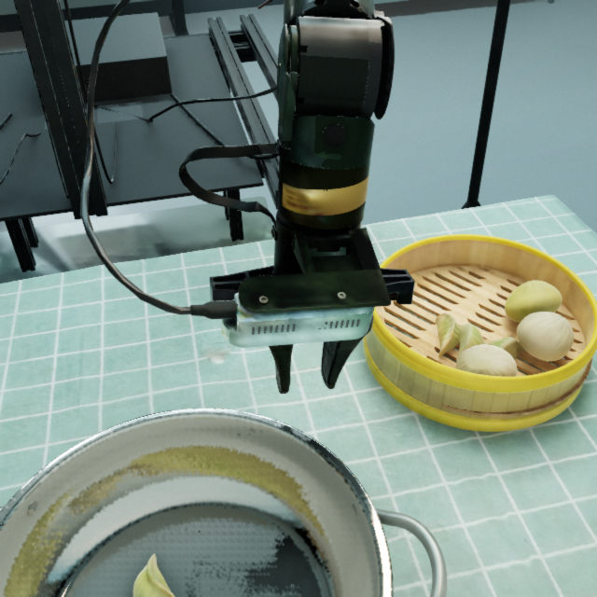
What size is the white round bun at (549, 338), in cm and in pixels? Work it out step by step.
Physical span ≈ 4.8 cm
Opposite edges: (527, 316), (565, 354)
Span in pixels = sqrt((565 - 527)^2 + (354 - 316)^2) = 54 px
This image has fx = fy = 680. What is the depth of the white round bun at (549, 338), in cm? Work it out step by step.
Depth = focal length * physical span / span in pixels = 680 * 4.8 / 54 = 60.4 cm
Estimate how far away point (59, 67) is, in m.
0.815
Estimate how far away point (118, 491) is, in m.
0.545
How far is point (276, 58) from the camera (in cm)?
130.3
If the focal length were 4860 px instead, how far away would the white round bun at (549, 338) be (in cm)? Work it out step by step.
Depth = focal length * physical span / span in pixels = 4860 * 4.8 / 54 = 432.0 cm
